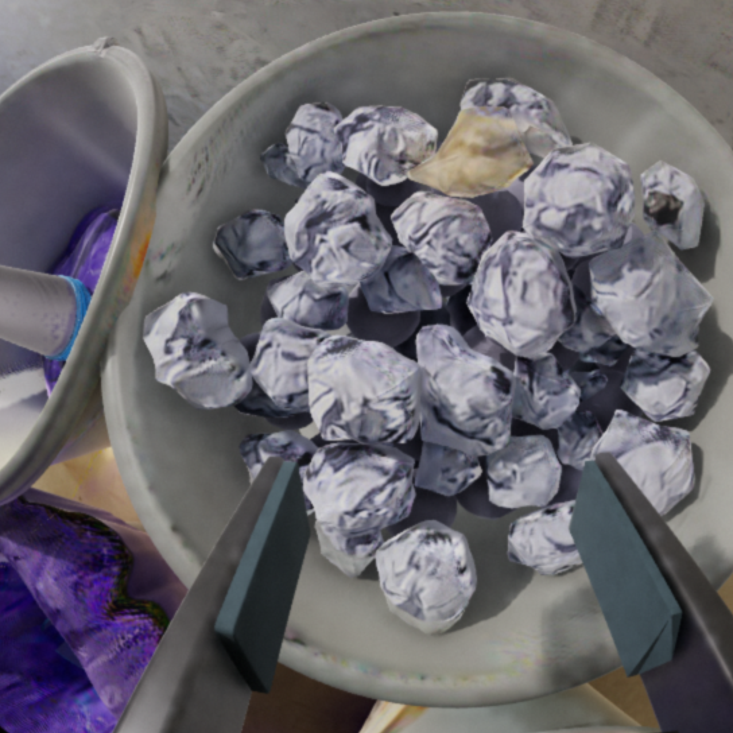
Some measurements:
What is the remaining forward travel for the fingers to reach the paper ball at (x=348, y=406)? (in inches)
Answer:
2.0 inches
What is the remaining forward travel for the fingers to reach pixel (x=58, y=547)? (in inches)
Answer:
1.5 inches
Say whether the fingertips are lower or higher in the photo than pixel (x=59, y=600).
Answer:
higher
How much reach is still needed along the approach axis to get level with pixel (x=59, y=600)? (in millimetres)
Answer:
14 millimetres
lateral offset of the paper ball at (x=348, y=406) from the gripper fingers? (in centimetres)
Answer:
2.8 centimetres to the left
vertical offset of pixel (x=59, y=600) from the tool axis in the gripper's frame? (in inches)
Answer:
4.4 inches down
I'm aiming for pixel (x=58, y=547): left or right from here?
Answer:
left
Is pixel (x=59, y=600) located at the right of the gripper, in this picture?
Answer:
no
